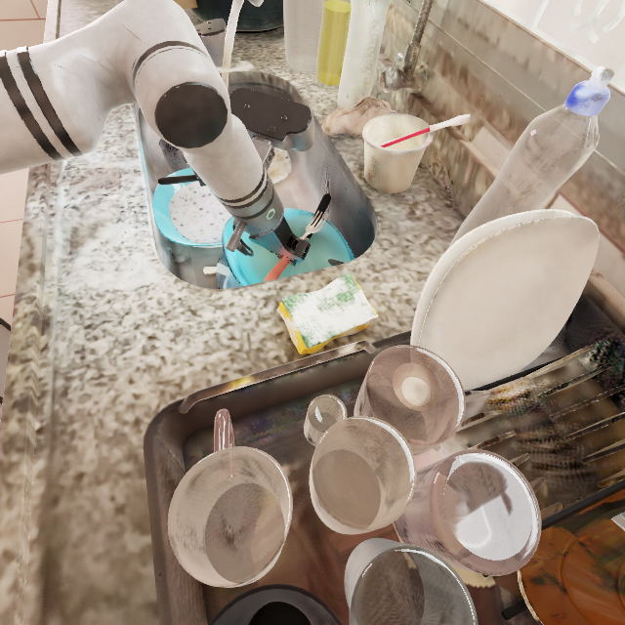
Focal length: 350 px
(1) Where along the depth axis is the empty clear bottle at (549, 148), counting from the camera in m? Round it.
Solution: 0.32
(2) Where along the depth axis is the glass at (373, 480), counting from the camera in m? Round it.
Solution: 0.22
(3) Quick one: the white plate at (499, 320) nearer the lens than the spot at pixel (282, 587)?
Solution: no
